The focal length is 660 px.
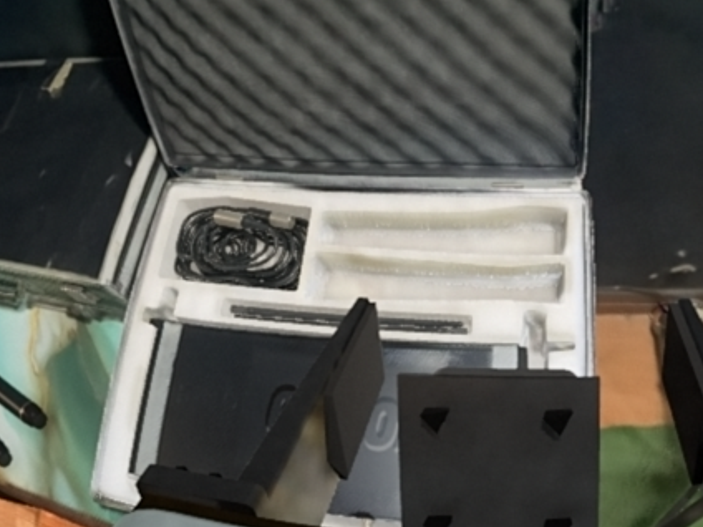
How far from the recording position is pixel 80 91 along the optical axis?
915mm

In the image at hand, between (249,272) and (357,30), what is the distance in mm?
306

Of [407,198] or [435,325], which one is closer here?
[435,325]

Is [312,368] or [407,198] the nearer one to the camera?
[312,368]

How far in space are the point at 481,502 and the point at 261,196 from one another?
2.353 ft

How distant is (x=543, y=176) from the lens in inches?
27.17

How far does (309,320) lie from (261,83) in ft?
0.858

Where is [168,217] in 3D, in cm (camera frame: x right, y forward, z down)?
(-22.9, 80.5, -4.8)

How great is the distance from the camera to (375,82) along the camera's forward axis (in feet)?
2.185

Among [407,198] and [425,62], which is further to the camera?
[407,198]

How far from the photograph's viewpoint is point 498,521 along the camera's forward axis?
3.37 inches

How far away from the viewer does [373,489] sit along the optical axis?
61.6 centimetres

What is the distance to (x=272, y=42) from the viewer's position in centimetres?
66.3

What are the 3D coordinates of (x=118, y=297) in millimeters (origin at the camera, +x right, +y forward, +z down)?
(-292, 797, 51)

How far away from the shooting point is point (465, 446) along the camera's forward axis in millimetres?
87

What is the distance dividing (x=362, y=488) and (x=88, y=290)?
42.1 cm

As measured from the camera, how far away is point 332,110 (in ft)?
2.322
